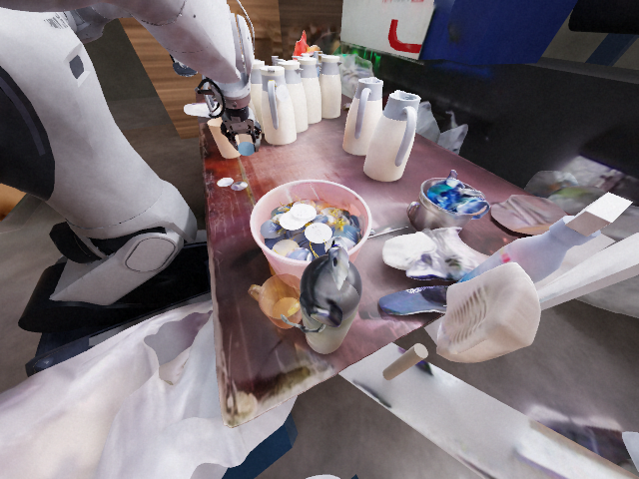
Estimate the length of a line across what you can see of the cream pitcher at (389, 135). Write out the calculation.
Real size ≈ 12.7 cm
Endpoints: (374, 130), (413, 143)
Size in pixels = sqrt((413 - 374)^2 + (143 - 130)^2) = 41 px
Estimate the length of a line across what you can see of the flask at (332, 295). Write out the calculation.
Real size ≈ 6.2 cm
Endpoints: (300, 279), (357, 309)
Size in pixels = sqrt((357 - 300)^2 + (309 - 279)^2) = 64 px
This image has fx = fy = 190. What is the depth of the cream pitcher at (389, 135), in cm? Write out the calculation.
Distance from the camera = focal length * real size / size in pixels = 190 * 12.7 / 41 = 58.9 cm
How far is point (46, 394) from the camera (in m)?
0.35
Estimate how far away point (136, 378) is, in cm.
38.6
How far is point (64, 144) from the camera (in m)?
0.32
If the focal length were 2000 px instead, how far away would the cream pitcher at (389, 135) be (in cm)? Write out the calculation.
Distance from the camera = focal length * real size / size in pixels = 2000 * 12.7 / 41 = 619.5 cm
